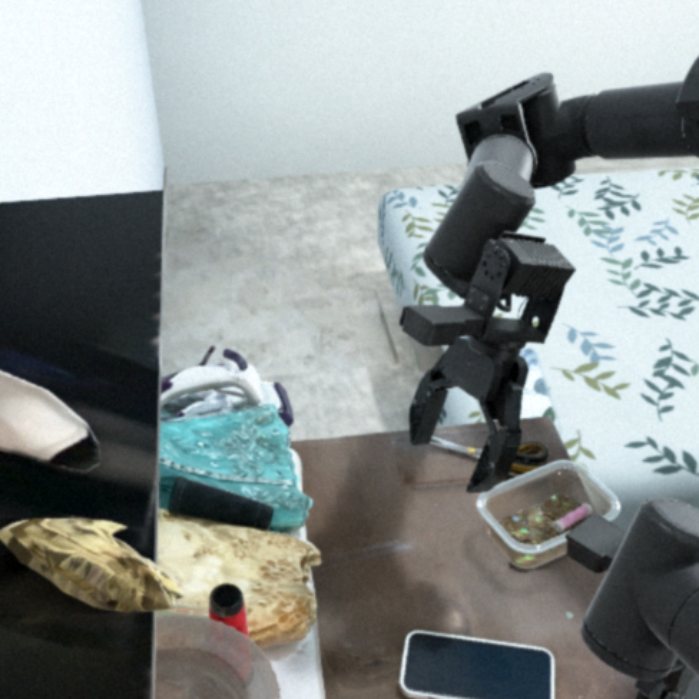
Question: Is the yellow fabric seen at (93, 555) in front of the black thread cone seen at (227, 510), as seen from the camera? (yes/no)
Answer: Yes

Question: the depth at the clear plastic sequin container seen at (583, 481)?
Answer: Approximately 1201 millimetres.

Question: Camera-to-white cloth seen at (35, 413) range?
Answer: The camera is 877 millimetres from the white cloth seen at (35, 413).

Question: How far does the white-edged phone seen at (470, 678) lie from the point of view of this shot?
Answer: Looks like 1006 millimetres.

